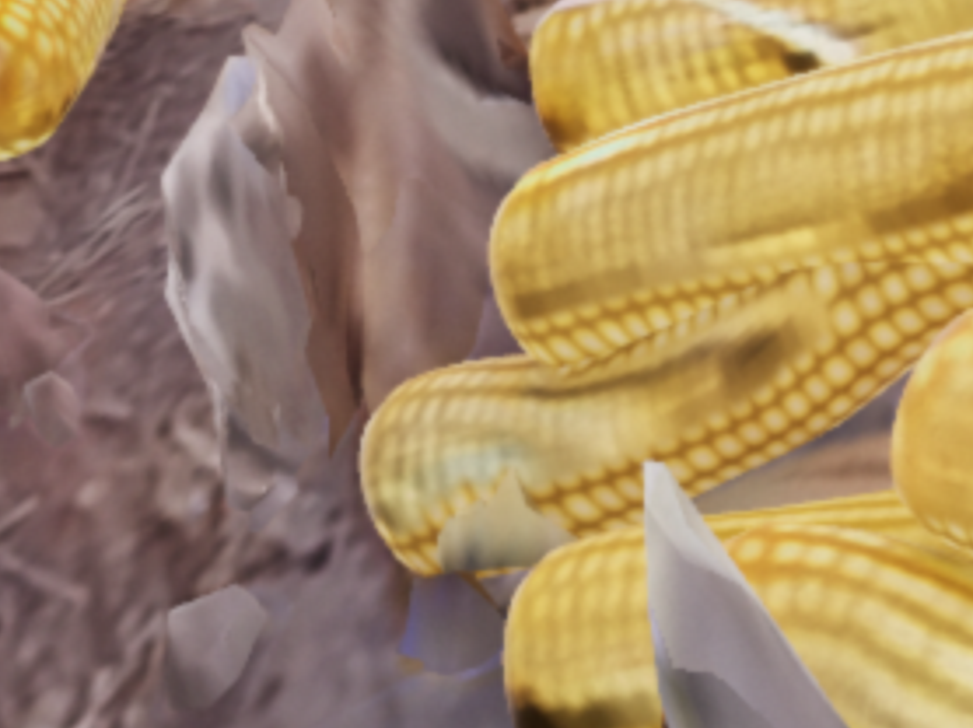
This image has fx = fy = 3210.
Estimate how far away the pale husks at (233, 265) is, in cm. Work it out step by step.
Actual size ≈ 10.4 cm
Opposite edges: (213, 91), (265, 525)
Size in pixels = √((265 - 213)² + (525 - 91)²) = 437 px
Distance = focal length × actual size / size in pixels = 3210 × 10.4 / 437 = 76.4 cm
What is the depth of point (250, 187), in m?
0.762
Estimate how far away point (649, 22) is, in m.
0.745
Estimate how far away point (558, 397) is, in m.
0.687
